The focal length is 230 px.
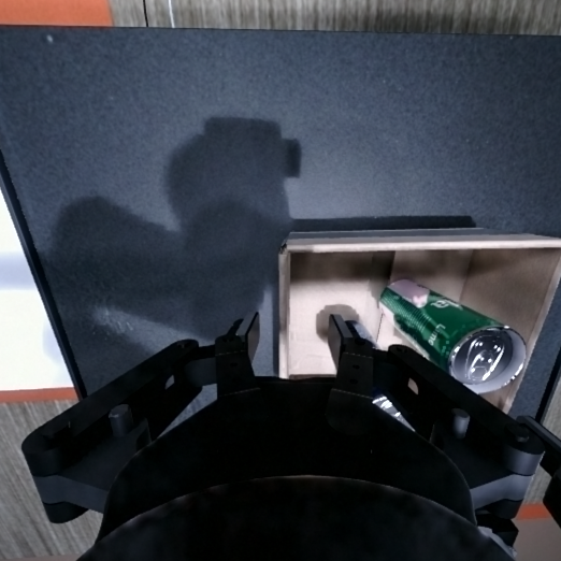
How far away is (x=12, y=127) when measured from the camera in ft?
0.827

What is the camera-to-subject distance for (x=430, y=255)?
0.243 m

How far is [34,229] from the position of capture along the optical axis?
27.3 centimetres

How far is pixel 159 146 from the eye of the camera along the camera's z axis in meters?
0.248

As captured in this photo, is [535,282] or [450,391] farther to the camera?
[535,282]

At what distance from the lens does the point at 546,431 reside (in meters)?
0.141

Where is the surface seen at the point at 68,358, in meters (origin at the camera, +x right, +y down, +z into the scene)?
(-0.249, 0.097, 0.301)

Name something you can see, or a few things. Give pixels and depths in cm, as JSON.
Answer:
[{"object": "green can", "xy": [464, 335], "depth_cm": 13.7}]

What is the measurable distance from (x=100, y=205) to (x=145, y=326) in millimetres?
136

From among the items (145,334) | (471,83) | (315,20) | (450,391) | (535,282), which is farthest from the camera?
(315,20)

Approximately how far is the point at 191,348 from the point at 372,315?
8.91 inches

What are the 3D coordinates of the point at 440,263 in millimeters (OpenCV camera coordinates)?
(183, -17, 247)

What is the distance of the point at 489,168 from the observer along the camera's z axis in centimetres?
23.2

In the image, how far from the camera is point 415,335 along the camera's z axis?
0.591 feet

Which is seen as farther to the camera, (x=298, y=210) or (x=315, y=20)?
(x=315, y=20)

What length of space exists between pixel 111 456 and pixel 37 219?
0.307 metres

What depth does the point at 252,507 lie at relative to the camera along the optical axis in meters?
0.023

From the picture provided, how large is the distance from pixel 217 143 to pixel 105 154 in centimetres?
10.8
